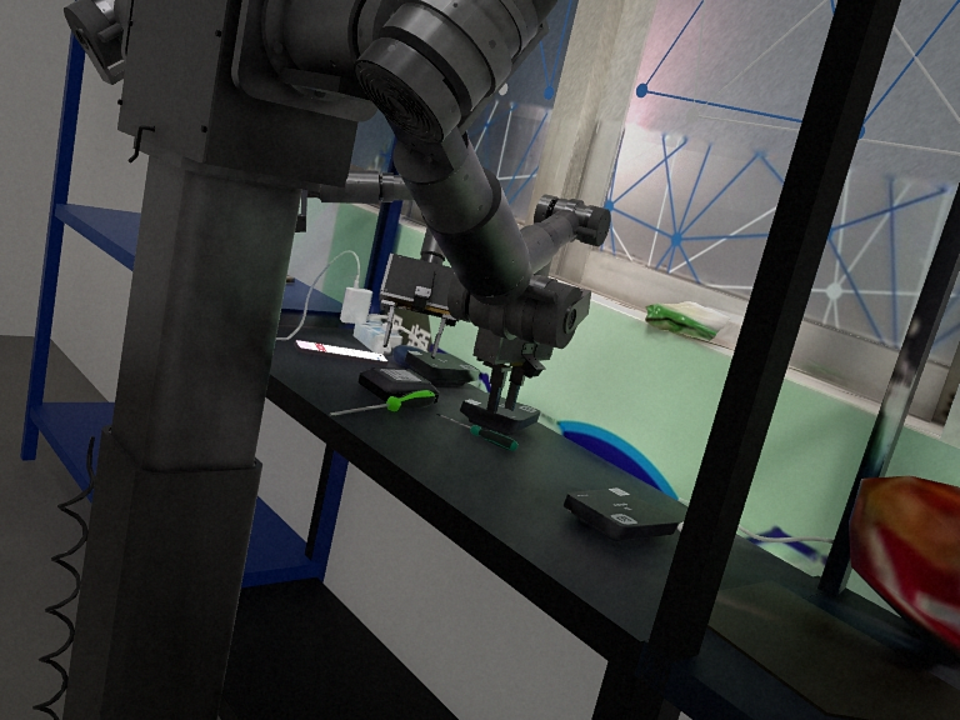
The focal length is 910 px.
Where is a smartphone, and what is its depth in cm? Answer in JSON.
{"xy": [365, 356], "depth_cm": 174.6}
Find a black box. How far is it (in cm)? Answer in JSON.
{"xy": [403, 384], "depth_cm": 153.7}
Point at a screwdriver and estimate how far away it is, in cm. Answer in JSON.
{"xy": [413, 403], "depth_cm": 149.8}
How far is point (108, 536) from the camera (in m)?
1.120
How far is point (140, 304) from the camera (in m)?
1.081
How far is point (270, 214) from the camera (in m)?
1.051
